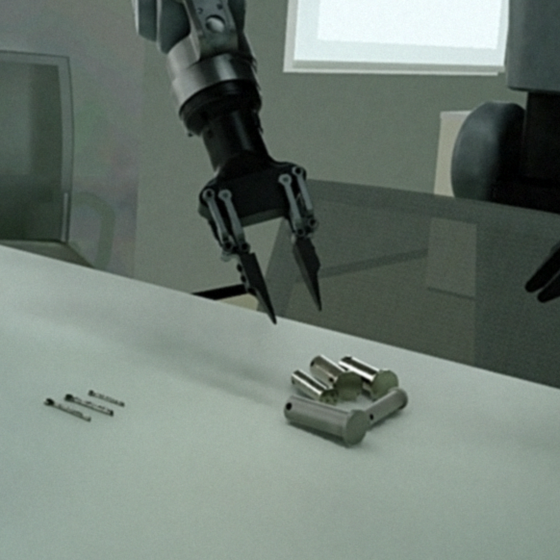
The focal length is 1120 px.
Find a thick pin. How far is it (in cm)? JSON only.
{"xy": [352, 435], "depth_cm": 81.5}
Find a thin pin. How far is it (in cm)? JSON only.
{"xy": [391, 401], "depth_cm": 88.3}
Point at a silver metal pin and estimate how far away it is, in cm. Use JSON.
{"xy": [306, 386], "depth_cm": 91.7}
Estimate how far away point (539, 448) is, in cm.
83.8
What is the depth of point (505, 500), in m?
0.74
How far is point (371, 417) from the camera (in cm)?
85.7
